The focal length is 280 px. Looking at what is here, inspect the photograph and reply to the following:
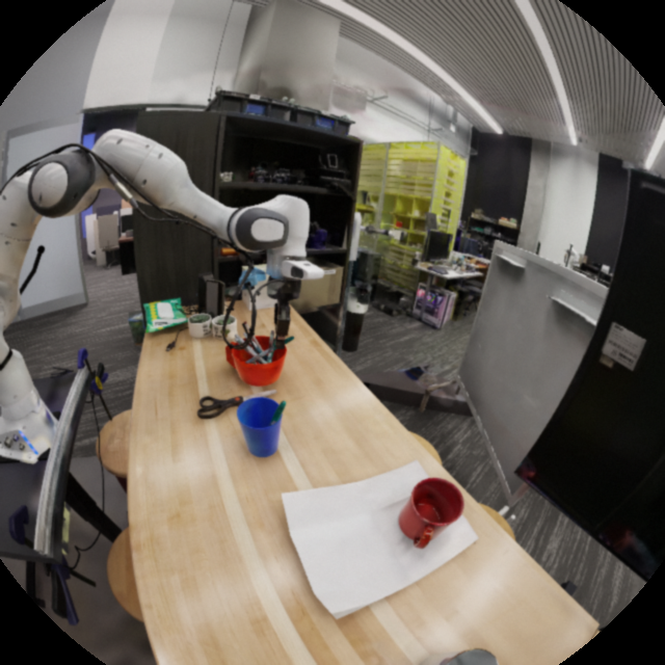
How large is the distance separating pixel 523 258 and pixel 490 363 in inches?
27.35

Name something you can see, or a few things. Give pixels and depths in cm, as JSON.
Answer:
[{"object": "white plant pot", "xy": [205, 327], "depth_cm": 82.1}, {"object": "blue plastic cup", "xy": [254, 418], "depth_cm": 50.7}, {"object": "dark red mug", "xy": [424, 501], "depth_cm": 40.5}, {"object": "black speaker", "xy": [213, 292], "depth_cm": 84.4}]

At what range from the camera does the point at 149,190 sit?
34.7cm

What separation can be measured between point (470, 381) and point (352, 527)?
5.829ft

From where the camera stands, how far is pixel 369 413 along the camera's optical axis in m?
0.625

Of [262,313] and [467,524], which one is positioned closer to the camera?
[467,524]

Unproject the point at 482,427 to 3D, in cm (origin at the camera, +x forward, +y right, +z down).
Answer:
(153.8, 97.0, 61.5)

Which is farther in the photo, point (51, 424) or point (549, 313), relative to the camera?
point (549, 313)

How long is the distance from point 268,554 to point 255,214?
1.897 feet

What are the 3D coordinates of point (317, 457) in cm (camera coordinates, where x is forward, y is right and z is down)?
(49.6, -2.9, 24.1)

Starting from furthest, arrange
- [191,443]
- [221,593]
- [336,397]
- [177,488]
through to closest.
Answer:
1. [336,397]
2. [191,443]
3. [177,488]
4. [221,593]

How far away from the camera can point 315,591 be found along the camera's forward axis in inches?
9.83

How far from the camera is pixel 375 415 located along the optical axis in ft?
2.037

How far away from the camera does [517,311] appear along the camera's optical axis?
1.333 metres

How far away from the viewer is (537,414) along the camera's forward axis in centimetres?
104.1

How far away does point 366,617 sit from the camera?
0.230 metres

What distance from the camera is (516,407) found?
4.021ft

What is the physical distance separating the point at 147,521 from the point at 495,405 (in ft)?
5.694
